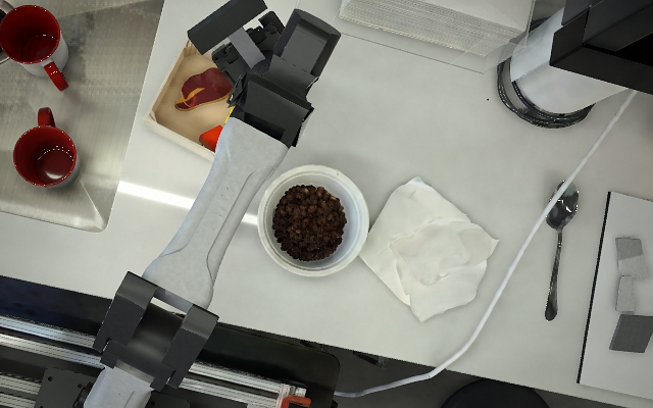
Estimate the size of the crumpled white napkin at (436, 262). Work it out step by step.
Physical size ≈ 18.8 cm
Opposite edges: (378, 215), (476, 294)
Size in pixels = √((476 - 378)² + (294 - 215)²) = 126 px
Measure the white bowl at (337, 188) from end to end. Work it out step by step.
Physical size ≈ 15.5 cm
Opposite edges: (313, 164), (313, 276)
Size in pixels = 276 - 164 = 112 px
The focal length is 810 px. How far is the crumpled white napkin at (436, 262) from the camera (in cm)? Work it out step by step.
Distance from the camera = focal length · physical size / size in pixels = 810 · 18.8 / 126 = 120.9 cm
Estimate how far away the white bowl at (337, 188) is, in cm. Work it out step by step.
Distance from the camera = focal length · physical size / size in pixels = 810 · 15.5 / 112 = 112.1 cm
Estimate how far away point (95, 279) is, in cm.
112.1
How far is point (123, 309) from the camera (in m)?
0.714
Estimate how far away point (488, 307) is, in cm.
116.4
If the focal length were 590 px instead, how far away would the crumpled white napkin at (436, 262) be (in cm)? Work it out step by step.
Distance from the camera = focal length · physical size / size in pixels = 590 · 18.8 / 126 = 88.0 cm
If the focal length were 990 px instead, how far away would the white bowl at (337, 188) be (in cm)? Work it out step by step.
Distance from the camera = focal length · physical size / size in pixels = 990 · 15.5 / 112 = 137.0 cm
